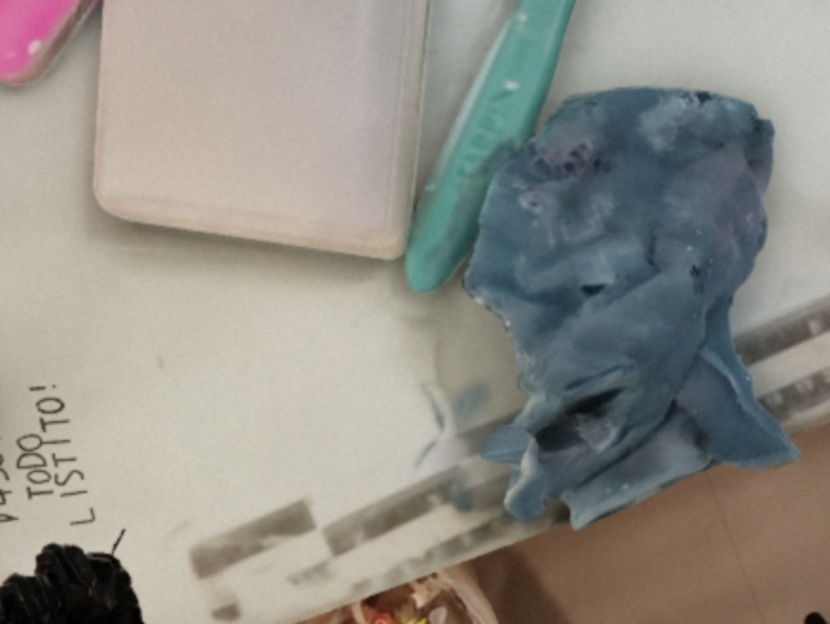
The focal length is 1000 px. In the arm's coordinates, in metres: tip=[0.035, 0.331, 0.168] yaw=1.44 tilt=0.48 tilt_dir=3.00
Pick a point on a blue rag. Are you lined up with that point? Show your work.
Blue rag: pixel (603, 353)
Spot straight below the gripper: (518, 465)
Offset right in the picture ≈ 0.021 m
Offset up in the picture ≈ 0.029 m
Picture right, in the arm's axes = (cos(yaw), sin(yaw)) = (cos(1.44), sin(1.44)) = (0.130, 0.991)
Picture up, in the arm's axes = (-sin(yaw), cos(yaw)) = (-0.991, 0.130)
Move = offset right · picture right + offset up · picture up = 0.021 · (0.130, 0.991) + 0.029 · (-0.991, 0.130) = (-0.026, 0.025) m
New position = tip + move = (0.035, 0.331) + (-0.026, 0.025) = (0.009, 0.356) m
Distance to move = √((-0.026)² + 0.025²) = 0.036 m
Lined up (within 0.02 m)? 0.036 ≥ 0.02, so no
